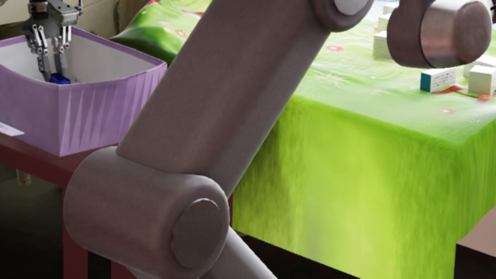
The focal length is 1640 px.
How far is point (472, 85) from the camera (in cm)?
287.2
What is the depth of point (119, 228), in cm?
222.4
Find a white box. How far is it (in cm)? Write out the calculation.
Location: (482, 82)
Edges: (480, 94), (484, 66)
Size in the image = sqrt((484 - 480)^2 + (94 - 66)^2) = 28 px
Physical size ≈ 5.1 cm
Depth = focal length * physical size / size in the image = 1640 * 5.1 / 28 = 298.7 cm
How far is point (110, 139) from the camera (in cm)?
295.7
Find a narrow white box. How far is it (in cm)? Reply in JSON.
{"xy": [431, 80], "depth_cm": 286.5}
